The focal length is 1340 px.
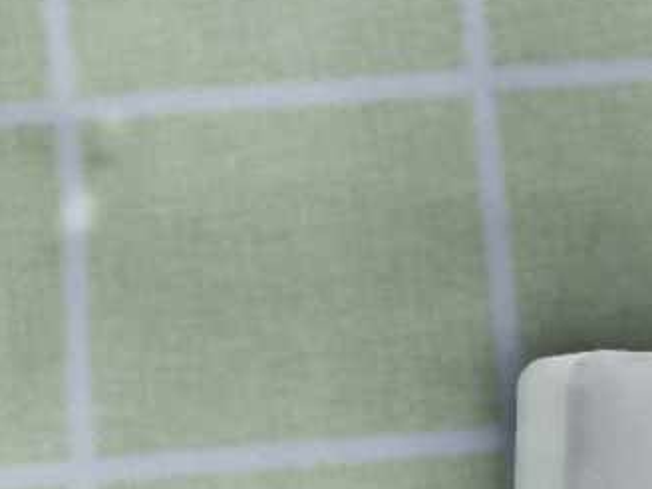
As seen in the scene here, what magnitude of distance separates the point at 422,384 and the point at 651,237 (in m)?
0.031

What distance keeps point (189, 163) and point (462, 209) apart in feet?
0.101

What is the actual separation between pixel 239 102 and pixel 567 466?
5.5cm

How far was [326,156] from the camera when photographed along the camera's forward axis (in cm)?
15.0

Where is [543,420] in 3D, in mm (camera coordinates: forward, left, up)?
(132, -22, -17)

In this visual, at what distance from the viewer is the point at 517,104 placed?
15.2cm

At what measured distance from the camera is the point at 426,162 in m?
0.151

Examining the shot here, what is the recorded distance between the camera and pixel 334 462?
0.479 feet

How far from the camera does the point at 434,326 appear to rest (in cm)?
14.9

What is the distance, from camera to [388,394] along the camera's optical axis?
0.483 feet

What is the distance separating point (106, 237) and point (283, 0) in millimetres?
33

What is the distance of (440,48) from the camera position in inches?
5.99

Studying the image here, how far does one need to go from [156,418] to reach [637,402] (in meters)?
0.053

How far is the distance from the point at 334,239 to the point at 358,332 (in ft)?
0.035

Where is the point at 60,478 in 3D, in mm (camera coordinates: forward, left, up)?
(144, 29, -25)

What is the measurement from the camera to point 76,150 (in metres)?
0.148

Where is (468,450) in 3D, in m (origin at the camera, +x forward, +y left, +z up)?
(0.147, -0.016, -0.023)

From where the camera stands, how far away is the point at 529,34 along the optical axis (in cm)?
15.3
